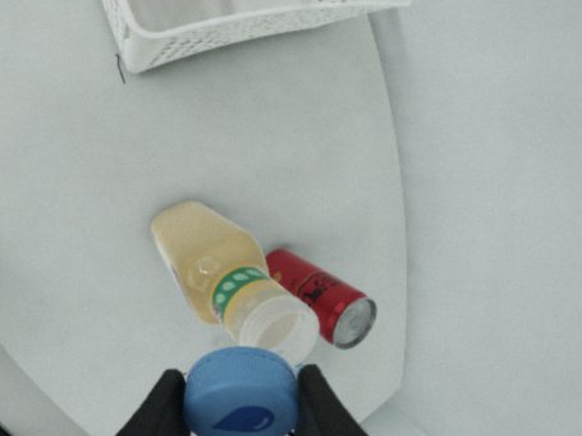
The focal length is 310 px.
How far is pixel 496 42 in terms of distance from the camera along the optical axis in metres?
0.258

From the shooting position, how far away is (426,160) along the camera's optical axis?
429 mm

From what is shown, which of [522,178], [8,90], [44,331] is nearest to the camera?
[8,90]

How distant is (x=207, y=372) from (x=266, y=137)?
0.298 meters

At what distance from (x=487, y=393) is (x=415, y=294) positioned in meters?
0.265

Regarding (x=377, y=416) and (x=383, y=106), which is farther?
(x=377, y=416)

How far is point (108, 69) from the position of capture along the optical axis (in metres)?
0.226

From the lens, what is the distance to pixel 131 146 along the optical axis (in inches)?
10.11

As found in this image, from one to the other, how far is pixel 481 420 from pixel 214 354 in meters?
0.728

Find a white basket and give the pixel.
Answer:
(154, 0)

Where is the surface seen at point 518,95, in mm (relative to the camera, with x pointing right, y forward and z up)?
(264, 268, 141)

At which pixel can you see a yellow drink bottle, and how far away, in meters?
(223, 270), 0.178 meters

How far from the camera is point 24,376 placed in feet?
0.829

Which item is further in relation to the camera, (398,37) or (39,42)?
(398,37)

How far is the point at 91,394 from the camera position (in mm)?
276

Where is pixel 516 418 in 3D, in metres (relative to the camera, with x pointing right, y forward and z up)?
(0.458, 0.397, -0.368)

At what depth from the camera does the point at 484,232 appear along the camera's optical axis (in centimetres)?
38.7

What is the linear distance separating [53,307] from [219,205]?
0.699 feet

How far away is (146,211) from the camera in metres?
0.279
